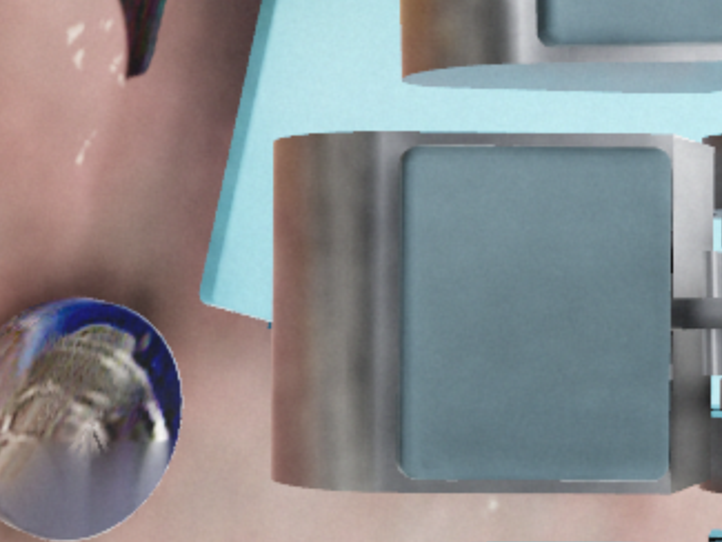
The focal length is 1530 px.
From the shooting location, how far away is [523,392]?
102mm

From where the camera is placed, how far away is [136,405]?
0.206 m

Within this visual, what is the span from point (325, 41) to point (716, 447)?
0.094 meters

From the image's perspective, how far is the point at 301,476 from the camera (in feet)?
0.344

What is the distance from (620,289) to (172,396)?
11.7 centimetres

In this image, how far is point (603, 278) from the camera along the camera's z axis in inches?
4.03

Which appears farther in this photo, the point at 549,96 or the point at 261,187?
the point at 549,96

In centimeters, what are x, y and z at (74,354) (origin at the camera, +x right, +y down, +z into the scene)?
(-3.7, 1.1, 19.8)

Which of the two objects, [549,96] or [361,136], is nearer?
[361,136]

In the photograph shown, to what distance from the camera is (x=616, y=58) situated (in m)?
0.110

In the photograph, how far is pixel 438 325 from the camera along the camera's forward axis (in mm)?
101

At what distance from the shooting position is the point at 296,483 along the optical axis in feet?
0.345

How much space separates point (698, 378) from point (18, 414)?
10.6cm

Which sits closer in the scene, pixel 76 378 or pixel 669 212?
pixel 669 212

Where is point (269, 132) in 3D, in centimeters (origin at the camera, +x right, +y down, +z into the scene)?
(-1.1, -1.7, 19.0)

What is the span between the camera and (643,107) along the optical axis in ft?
0.738
